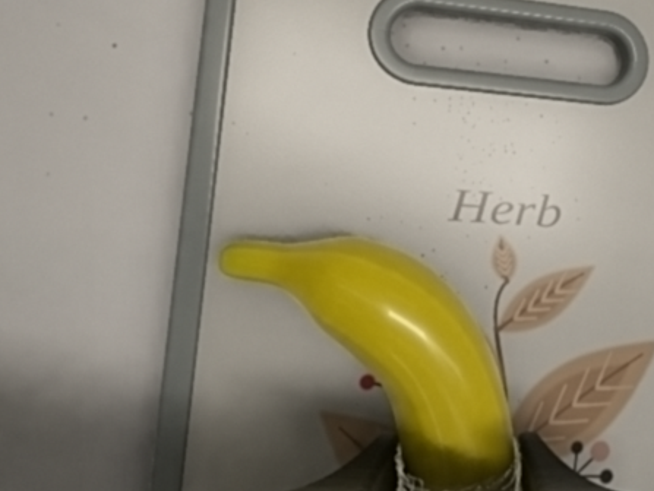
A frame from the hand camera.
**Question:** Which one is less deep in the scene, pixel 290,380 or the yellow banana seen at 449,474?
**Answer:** the yellow banana seen at 449,474

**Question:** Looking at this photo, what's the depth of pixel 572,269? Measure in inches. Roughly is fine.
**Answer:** 9 in

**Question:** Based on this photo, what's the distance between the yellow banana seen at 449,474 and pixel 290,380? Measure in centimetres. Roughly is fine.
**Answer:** 8 cm

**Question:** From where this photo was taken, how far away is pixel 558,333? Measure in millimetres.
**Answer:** 227 mm

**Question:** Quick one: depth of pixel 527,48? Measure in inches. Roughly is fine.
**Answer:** 9 in

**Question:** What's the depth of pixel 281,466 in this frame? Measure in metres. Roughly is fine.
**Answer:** 0.24 m

